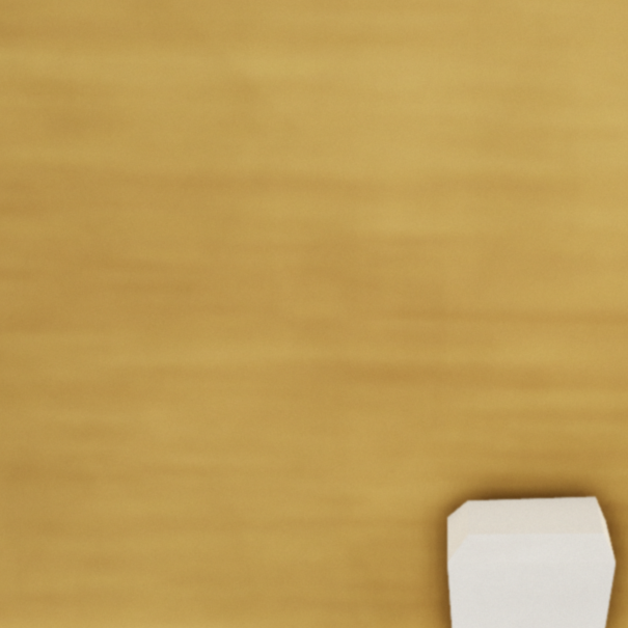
From the look of it, the spot at <485, 619> is 7.2 in from the camera.
The straight-line distance between the spot at <596, 597> and the spot at <526, 542> is 0.4 in.
Measured from the camera, the spot at <583, 570> is 7.0 in away.
The straight-line distance between the spot at <524, 499> and the spot at <493, 560> is 0.5 in.
Seen from the camera, the spot at <526, 542> lies at a depth of 7.1 in.
In camera coordinates, the spot at <524, 499> has a depth of 7.5 in.
From the spot at <492, 506> to the spot at <485, 619> it is 0.6 in.
